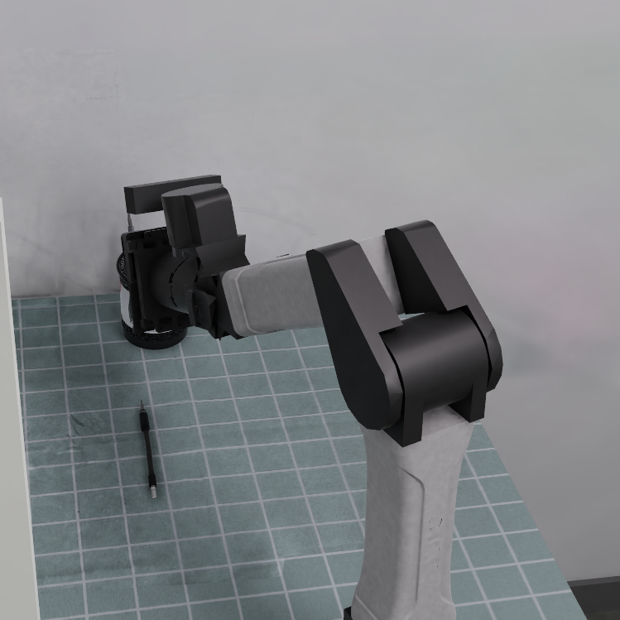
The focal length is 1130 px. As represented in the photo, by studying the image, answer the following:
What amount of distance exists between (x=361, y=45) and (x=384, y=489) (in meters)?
0.641

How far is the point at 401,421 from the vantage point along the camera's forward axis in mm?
723

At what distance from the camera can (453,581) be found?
3.607 ft

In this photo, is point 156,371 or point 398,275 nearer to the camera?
point 398,275

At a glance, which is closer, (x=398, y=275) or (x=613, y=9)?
(x=398, y=275)

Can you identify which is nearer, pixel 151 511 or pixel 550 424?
pixel 151 511

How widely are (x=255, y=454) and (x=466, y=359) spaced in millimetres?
518

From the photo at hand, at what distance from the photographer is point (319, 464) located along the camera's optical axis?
1.206 metres

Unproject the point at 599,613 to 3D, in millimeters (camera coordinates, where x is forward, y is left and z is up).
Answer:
(2030, -506, -532)

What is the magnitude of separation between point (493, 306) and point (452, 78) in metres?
0.365

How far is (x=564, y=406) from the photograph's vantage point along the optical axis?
5.613 ft

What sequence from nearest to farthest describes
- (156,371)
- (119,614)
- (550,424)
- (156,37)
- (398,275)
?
(398,275) < (119,614) < (156,37) < (156,371) < (550,424)

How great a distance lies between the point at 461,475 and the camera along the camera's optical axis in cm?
121.3

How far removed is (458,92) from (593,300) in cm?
41.3

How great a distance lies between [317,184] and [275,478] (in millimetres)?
382

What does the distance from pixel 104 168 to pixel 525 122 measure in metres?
0.510

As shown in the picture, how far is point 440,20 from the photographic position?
1.271m

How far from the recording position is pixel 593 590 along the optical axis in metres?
1.989

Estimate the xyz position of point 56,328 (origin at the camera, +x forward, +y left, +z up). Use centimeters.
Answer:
(134.5, 30.5, -2.2)

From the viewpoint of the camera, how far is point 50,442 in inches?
47.05

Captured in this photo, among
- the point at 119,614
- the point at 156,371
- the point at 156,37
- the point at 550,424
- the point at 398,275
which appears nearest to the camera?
the point at 398,275

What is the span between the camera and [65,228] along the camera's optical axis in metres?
1.333

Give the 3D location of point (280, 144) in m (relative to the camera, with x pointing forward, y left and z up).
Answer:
(1.326, 0.035, 0.195)
